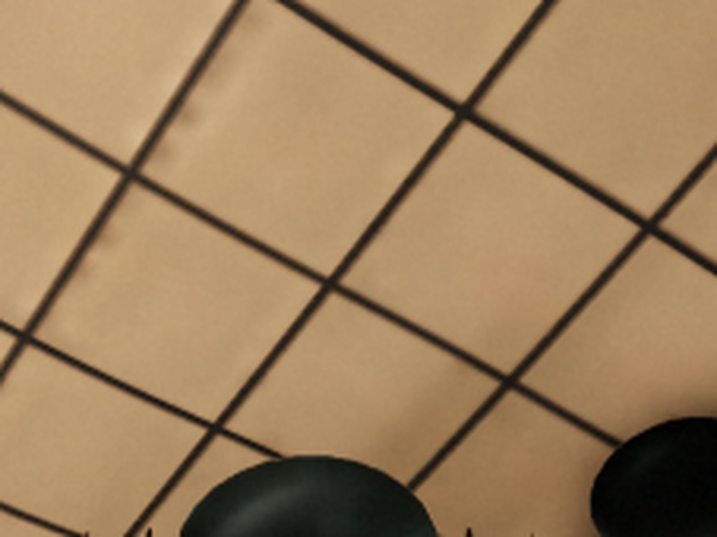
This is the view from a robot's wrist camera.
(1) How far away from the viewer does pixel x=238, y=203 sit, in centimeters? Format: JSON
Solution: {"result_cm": 11.8}
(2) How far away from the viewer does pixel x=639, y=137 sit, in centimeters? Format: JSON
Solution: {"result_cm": 11.9}
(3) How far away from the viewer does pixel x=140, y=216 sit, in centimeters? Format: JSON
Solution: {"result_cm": 11.8}
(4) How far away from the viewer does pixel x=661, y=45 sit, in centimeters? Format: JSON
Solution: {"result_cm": 11.4}
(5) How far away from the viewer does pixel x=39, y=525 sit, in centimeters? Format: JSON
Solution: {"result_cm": 13.8}
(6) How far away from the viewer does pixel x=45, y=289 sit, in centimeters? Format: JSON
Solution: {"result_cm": 12.1}
